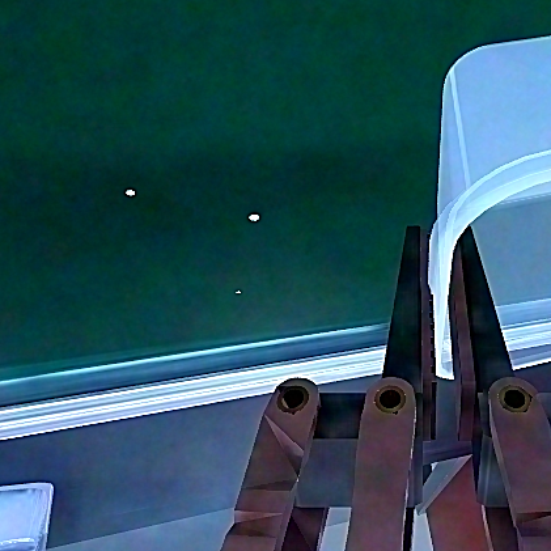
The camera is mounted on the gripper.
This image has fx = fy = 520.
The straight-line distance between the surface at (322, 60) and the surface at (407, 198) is 8.5 cm.
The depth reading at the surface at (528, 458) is 8.8 cm.
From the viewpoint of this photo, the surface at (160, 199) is 21.6 cm away.
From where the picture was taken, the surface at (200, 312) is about 29.5 cm away.
